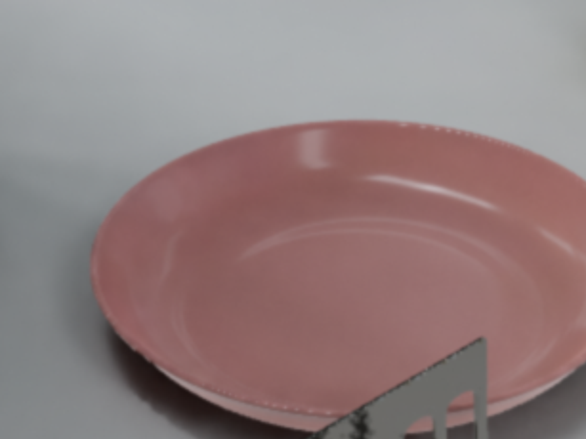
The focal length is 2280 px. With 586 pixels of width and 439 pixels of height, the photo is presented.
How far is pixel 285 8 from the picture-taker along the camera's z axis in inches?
41.27

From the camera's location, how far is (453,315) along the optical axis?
822mm

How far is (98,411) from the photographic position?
78.3 cm

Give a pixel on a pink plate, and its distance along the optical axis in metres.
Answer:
(237, 285), 0.840 metres

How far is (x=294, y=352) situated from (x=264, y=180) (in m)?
0.107

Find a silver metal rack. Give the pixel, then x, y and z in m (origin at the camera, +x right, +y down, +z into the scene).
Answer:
[367, 424], at (0.022, 0.061, 0.676)

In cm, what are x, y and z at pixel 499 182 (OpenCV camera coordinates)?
(8.0, -1.4, 88.1)

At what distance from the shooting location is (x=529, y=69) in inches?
39.19

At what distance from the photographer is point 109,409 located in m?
0.784

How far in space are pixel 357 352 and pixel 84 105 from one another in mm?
222

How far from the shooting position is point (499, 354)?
2.632 ft

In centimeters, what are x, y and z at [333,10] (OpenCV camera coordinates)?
(1.8, -9.6, 104.6)

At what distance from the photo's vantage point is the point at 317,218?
0.881m

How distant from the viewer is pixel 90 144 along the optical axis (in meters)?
0.942
